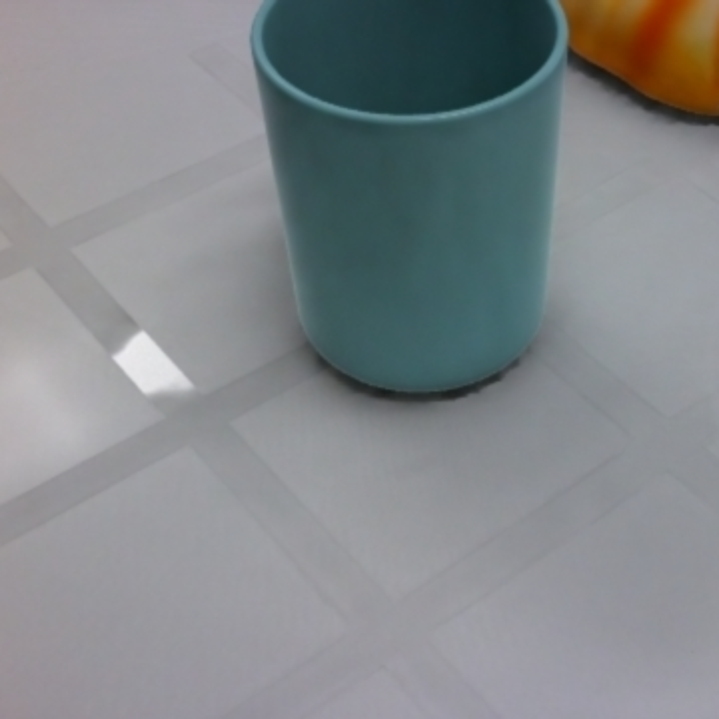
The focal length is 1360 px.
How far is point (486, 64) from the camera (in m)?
0.372
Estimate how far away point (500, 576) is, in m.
0.337
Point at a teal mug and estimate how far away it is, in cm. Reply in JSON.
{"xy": [432, 160], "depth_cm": 31.1}
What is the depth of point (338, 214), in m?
0.328
